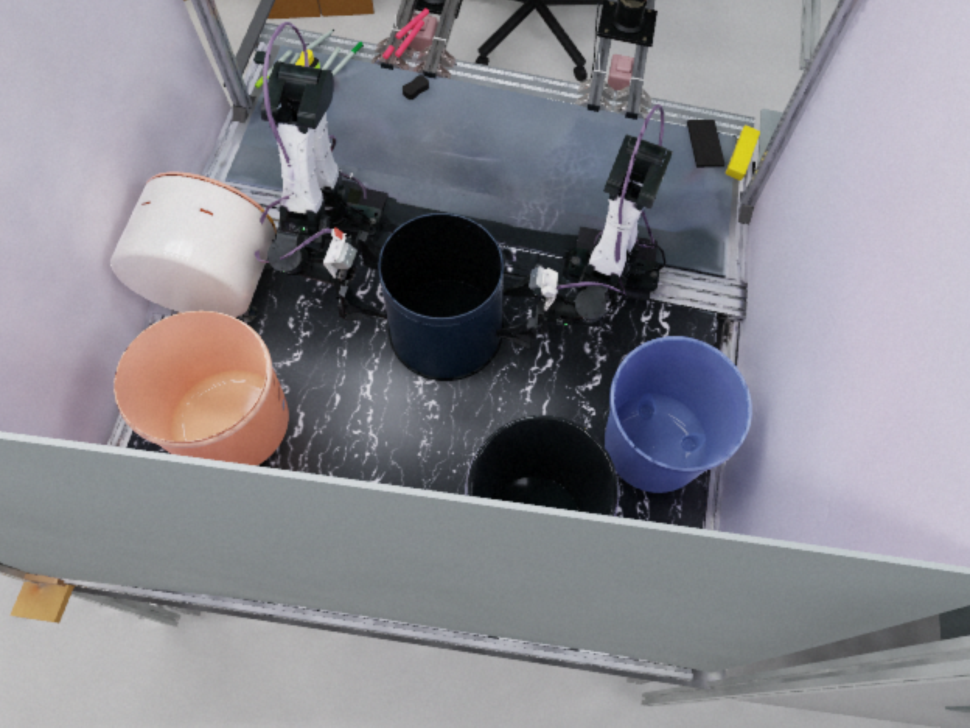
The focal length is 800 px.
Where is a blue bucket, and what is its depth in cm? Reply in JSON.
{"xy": [687, 419], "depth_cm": 162.9}
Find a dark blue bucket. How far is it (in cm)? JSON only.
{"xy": [459, 327], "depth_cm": 142.4}
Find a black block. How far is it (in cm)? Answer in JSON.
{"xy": [704, 159], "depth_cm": 193.2}
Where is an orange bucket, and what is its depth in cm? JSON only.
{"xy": [221, 392], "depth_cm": 154.5}
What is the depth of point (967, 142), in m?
0.943
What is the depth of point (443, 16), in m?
2.004
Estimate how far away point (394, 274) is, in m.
1.552
